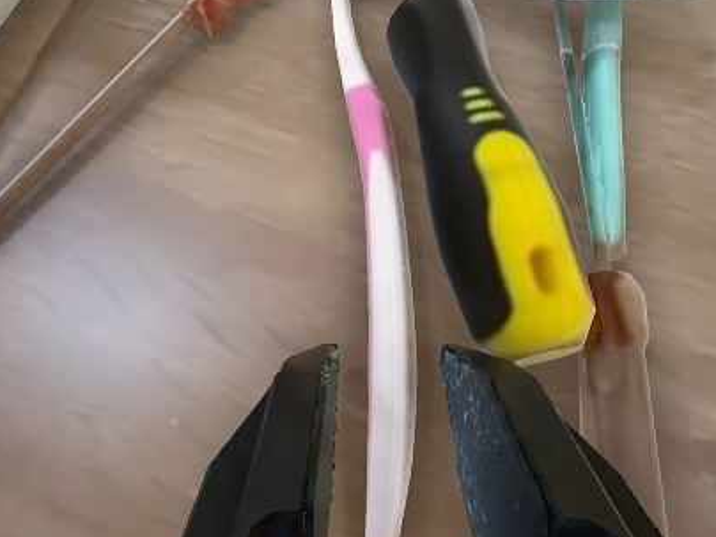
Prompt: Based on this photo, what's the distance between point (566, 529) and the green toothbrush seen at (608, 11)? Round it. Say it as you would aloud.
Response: Fourteen centimetres

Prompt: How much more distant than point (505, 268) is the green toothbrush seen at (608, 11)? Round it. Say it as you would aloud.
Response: Four centimetres

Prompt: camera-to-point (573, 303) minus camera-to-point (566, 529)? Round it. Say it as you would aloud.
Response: Four centimetres

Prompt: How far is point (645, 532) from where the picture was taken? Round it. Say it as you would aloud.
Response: Five centimetres

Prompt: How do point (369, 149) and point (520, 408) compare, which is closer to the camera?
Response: Point (520, 408)

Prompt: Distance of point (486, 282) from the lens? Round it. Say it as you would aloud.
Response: Nine centimetres

